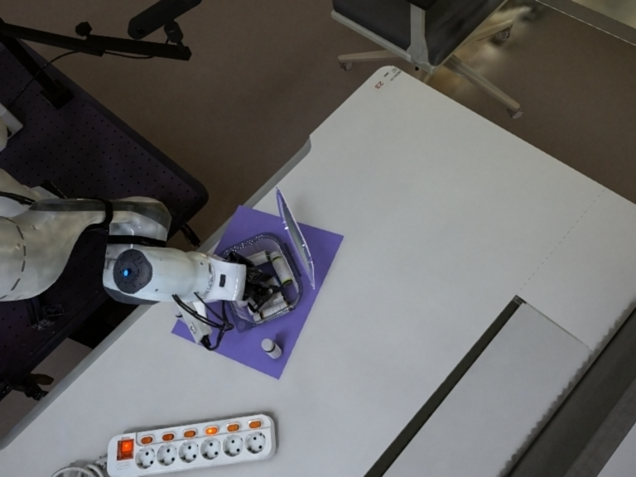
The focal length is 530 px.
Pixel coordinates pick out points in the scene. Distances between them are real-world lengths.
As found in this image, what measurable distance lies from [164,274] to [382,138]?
0.645m

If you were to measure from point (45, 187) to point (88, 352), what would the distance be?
88.8 cm

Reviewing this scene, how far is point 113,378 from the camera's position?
1.098m

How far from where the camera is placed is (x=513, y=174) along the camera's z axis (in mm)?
1148

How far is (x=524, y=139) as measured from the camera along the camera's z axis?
6.572ft

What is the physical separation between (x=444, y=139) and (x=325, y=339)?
531mm

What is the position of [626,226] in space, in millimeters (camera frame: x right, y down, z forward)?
(616, -24, 1058)

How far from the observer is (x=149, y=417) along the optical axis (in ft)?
3.444

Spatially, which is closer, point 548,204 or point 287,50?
point 548,204

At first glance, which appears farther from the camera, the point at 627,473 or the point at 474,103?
the point at 474,103

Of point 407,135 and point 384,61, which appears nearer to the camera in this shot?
point 407,135

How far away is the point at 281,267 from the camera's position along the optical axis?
111.2 centimetres

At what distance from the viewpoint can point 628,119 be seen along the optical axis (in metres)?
1.967

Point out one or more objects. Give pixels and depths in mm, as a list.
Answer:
- white power strip [209, 441]: 990 mm
- yellow-green banded bottle [279, 261]: 1119 mm
- power cord [89, 472]: 1000 mm

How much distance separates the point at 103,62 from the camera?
8.406ft

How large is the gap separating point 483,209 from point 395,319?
0.306 metres

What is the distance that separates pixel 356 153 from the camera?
4.057 ft

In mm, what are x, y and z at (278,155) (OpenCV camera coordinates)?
(-160, -339, 2158)
